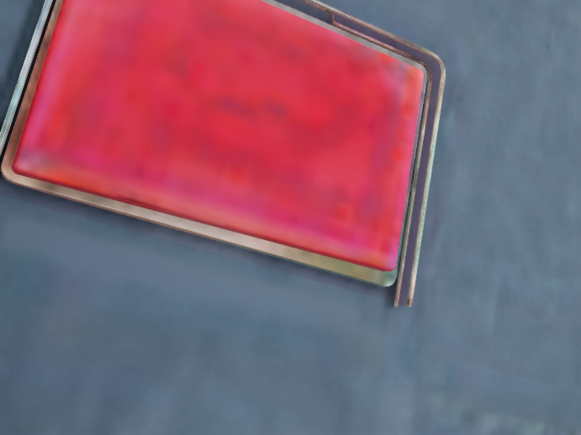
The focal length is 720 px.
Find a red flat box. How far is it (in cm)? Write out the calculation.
Position in the image: (171, 65)
Endpoints: (27, 51), (432, 165)
Apparent span = sqrt((432 - 27)**2 + (165 - 51)**2) = 421 px
Physical span ~ 12.7 cm
Depth = focal length * physical span / apparent span = 720 * 12.7 / 421 = 21.7 cm
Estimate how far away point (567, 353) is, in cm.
27.0
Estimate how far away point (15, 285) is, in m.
0.182
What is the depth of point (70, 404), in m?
0.184
